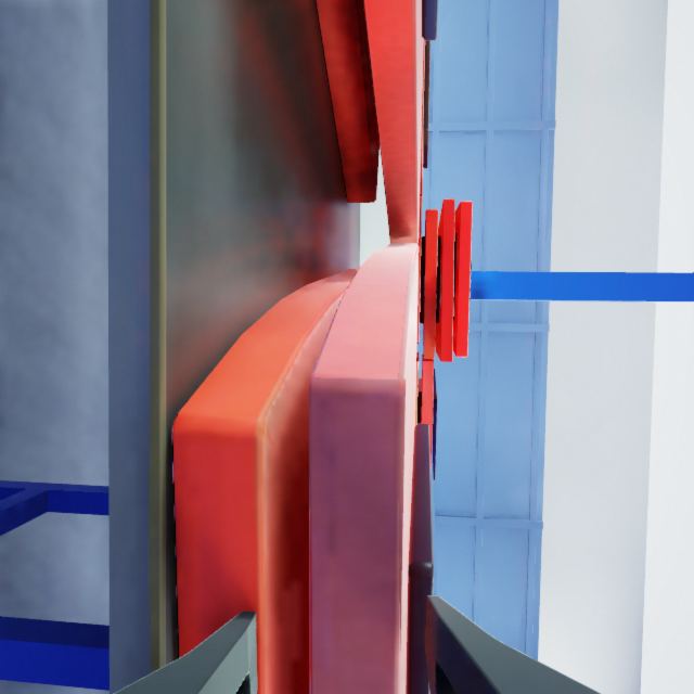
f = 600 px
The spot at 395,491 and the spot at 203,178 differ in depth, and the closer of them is the spot at 395,491.
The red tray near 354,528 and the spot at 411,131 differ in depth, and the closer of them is the red tray near 354,528.
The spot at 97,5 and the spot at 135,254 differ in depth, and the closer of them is the spot at 135,254.
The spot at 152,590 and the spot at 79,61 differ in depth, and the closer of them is the spot at 152,590.
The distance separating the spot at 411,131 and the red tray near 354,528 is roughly 23.3 cm.
